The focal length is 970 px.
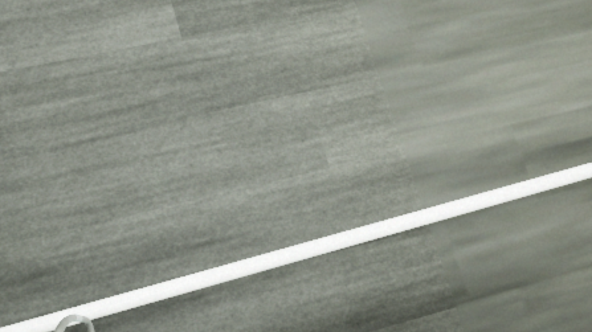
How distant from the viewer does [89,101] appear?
6.667ft

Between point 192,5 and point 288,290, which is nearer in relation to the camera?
point 288,290

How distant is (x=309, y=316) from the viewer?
2.007 metres

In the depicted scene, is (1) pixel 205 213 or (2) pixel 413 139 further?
(2) pixel 413 139

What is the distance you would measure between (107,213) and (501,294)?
2.819ft

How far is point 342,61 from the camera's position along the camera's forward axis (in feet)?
7.190

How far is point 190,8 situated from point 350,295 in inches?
28.26

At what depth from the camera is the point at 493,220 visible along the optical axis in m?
2.164

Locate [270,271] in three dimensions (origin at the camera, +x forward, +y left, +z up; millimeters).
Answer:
(2016, 52, -220)

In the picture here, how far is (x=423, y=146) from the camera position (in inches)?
85.71

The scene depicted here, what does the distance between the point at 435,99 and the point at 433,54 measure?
11.0cm

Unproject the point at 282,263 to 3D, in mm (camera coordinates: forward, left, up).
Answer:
(1998, 27, -201)

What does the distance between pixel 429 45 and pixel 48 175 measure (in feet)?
2.986

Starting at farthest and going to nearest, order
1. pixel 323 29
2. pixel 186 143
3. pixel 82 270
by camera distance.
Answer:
pixel 323 29, pixel 186 143, pixel 82 270

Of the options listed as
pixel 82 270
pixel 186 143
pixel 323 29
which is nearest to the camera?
pixel 82 270

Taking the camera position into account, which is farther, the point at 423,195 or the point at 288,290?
the point at 423,195

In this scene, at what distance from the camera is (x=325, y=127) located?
2.136 m

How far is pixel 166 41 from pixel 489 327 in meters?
0.929

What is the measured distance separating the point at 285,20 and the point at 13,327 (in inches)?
35.04

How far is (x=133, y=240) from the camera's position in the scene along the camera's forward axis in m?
1.970

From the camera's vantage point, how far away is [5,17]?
2.043m

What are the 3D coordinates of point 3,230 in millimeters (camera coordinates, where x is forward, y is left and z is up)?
(1916, 582, -129)

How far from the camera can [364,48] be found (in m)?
2.214
